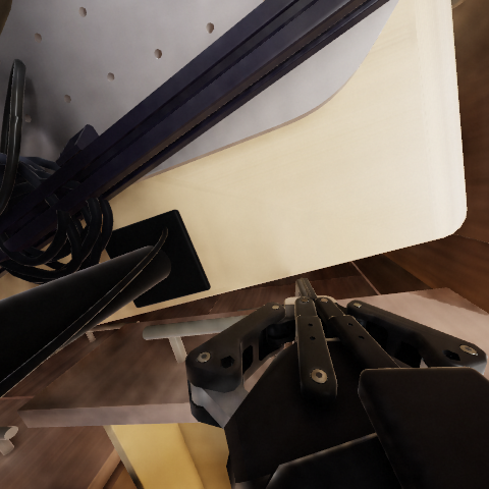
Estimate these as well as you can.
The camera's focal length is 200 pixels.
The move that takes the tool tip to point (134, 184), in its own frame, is 14 cm left, 9 cm up and 3 cm forward.
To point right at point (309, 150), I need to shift 0 cm right and 11 cm up.
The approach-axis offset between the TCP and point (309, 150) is 1 cm.
